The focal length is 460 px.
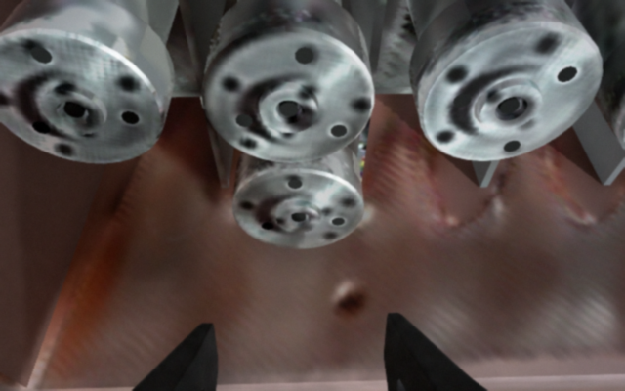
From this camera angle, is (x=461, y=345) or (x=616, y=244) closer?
(x=461, y=345)

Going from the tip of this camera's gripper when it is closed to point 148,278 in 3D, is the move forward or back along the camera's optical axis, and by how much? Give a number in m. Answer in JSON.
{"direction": "forward", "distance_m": 0.037}

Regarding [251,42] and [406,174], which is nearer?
[251,42]

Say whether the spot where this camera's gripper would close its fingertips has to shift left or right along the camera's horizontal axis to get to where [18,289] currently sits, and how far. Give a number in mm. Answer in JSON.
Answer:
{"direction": "left", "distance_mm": 75}

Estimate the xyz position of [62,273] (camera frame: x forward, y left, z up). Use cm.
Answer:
(14.4, 7.8, -2.4)

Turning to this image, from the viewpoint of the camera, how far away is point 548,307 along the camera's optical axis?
0.142 m

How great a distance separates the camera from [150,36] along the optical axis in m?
0.098

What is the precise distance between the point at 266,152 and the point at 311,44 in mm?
30

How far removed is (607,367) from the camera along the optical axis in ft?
0.430

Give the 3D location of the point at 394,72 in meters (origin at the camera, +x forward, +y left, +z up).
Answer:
(0.137, -0.024, 0.036)

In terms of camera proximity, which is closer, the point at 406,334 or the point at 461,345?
the point at 406,334

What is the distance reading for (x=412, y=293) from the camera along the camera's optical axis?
14.5 cm

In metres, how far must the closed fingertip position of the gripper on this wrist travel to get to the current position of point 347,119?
0.053

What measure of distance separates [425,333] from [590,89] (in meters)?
0.080

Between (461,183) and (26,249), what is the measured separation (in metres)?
0.142

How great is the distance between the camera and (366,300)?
14.3 cm

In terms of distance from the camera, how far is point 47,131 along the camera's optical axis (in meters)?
0.102

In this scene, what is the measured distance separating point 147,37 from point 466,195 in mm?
119

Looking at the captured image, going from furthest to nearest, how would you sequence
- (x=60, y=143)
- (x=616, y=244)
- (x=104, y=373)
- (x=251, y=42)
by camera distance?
(x=616, y=244) > (x=104, y=373) > (x=60, y=143) > (x=251, y=42)

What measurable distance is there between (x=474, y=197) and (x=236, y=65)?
0.110m

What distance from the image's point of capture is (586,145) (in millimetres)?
179

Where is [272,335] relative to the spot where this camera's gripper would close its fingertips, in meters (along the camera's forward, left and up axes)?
(0.026, 0.009, -0.007)

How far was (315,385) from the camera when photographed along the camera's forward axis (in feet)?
0.422

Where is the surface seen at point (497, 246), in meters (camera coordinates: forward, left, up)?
(0.155, -0.062, -0.017)

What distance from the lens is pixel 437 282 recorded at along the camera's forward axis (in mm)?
147

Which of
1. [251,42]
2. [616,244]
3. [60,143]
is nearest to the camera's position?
[251,42]

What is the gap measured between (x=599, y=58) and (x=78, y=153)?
0.367 feet
